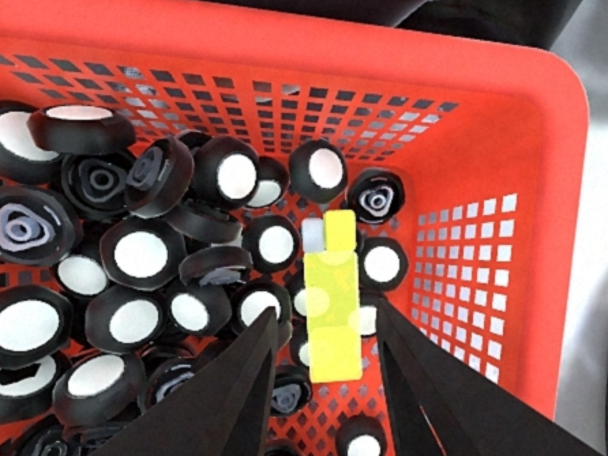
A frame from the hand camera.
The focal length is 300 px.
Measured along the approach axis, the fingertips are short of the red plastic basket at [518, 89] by 2.0 centimetres.
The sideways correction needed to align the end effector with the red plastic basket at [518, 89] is 6.1 centimetres to the right.
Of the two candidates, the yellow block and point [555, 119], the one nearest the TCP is the yellow block.
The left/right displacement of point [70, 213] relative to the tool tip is 9.5 centimetres to the left.
